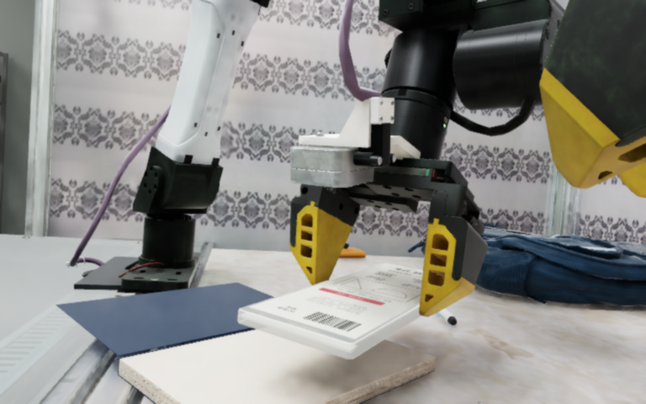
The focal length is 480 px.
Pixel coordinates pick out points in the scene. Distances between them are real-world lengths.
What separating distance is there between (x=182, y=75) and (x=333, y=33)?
0.48 metres

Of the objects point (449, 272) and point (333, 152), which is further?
point (449, 272)

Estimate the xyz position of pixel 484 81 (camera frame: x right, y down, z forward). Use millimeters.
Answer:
(107, -80, 319)

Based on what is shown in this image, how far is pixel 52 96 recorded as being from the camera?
863 mm

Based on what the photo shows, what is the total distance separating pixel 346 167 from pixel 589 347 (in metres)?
0.32

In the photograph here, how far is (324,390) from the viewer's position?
11.20 inches

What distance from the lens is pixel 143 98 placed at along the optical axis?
0.90m

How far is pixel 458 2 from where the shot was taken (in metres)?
0.33

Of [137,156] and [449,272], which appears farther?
[137,156]

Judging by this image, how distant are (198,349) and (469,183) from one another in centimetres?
80.5

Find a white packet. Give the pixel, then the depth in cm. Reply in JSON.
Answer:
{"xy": [354, 304], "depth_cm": 31.2}

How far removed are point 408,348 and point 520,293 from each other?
0.31 meters

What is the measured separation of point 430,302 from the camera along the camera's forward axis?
310 millimetres

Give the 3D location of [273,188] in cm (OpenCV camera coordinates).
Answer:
(-9.7, -2.6, 95.2)

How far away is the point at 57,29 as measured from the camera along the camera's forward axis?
86.3 cm

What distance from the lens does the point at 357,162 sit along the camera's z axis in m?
0.28

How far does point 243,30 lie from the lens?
1.763 feet

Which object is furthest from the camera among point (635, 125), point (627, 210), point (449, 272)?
point (627, 210)
